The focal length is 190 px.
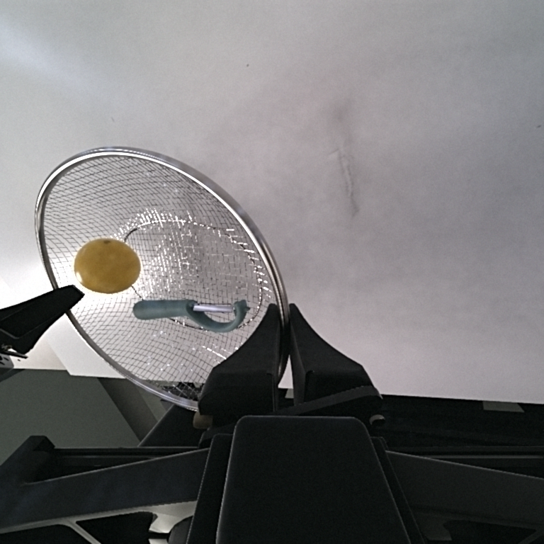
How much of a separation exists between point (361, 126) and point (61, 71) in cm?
35.7

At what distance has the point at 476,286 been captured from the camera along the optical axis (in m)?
0.153

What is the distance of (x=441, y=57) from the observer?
0.391 ft

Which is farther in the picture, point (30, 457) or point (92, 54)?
point (92, 54)

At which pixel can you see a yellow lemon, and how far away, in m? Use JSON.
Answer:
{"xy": [115, 267], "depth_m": 0.193}

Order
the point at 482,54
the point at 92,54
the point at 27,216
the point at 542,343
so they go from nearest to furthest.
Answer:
the point at 482,54, the point at 542,343, the point at 92,54, the point at 27,216

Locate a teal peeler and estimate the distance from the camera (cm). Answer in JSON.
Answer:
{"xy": [161, 312], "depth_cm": 20.6}

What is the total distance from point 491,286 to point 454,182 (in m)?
0.088

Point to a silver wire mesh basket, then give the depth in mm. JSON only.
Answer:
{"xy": [42, 250], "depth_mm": 216}

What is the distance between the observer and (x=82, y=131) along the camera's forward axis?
0.809 feet

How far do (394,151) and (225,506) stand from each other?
196 millimetres

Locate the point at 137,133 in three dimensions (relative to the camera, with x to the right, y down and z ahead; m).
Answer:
(-0.156, -0.160, 0.218)

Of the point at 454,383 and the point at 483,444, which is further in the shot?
the point at 483,444

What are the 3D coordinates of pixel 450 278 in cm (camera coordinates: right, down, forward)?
(14.9, 0.5, 15.7)

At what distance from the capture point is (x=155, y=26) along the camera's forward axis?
0.173m

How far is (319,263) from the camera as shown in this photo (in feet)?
0.632

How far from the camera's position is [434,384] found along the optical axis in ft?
0.630

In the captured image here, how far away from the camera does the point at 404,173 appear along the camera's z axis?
5.70 inches

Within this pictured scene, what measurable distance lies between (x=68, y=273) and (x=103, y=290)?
0.308m

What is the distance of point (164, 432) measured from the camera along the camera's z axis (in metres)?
0.301
